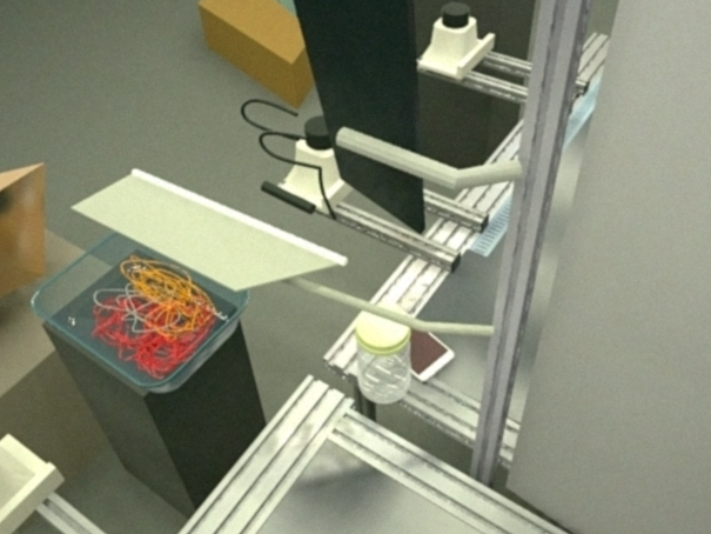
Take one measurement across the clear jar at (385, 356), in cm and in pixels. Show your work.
Real span ~ 7.7 cm
Opposite edges: (357, 358), (409, 356)
Span in the image = sqrt((409 - 357)**2 + (358 - 356)**2) = 52 px
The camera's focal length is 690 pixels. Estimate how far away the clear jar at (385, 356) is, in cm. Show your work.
Distance = focal length * real span / span in the image = 690 * 7.7 / 52 = 102.2 cm
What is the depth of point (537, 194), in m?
0.609
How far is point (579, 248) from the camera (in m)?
0.674
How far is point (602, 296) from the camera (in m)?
0.694
